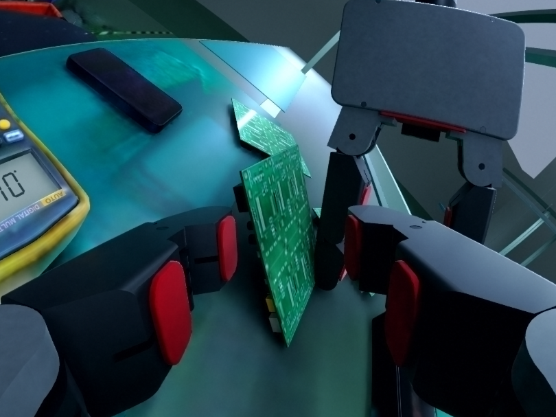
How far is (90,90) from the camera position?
9.56 inches

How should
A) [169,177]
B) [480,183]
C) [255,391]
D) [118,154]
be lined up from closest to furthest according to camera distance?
[255,391], [480,183], [118,154], [169,177]

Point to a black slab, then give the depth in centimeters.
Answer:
[123,78], 27.5 centimeters

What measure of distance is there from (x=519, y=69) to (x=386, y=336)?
0.243 meters

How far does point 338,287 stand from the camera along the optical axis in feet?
1.103

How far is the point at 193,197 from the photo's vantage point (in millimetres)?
264

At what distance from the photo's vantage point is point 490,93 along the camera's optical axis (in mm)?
180

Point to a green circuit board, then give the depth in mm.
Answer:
(286, 227), 238 mm

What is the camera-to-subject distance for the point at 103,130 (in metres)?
0.227

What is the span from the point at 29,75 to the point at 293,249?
312mm

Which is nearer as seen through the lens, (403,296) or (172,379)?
(403,296)

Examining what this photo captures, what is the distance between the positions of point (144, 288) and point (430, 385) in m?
0.088

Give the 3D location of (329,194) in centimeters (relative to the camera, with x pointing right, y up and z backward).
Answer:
(4.9, 1.3, -27.1)

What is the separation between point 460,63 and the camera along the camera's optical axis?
18.7cm

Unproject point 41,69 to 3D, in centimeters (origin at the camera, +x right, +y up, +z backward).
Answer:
(-24.8, 13.8, -20.1)

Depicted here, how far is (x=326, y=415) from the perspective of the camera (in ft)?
0.631

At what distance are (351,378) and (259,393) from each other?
11.3cm

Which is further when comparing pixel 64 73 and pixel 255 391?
pixel 64 73

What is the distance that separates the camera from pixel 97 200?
18.4cm
